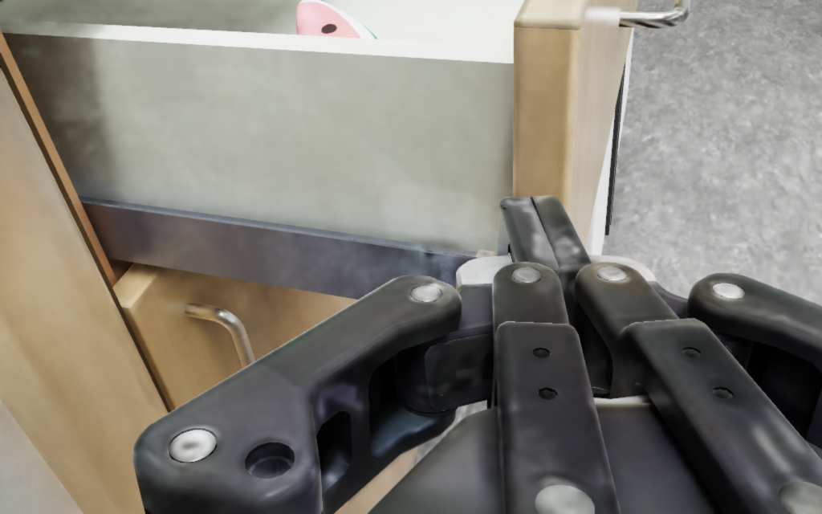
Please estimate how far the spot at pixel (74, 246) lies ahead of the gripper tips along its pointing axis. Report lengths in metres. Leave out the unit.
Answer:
0.132
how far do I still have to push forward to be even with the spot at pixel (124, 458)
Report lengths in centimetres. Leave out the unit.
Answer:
12.9
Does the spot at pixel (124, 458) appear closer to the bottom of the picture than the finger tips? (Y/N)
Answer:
Y
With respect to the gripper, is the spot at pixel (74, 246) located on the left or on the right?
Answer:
left
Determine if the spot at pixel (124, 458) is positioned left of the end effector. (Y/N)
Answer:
Y
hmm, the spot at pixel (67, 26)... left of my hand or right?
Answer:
left
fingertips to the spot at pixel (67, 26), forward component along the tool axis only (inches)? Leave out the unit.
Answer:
6.5
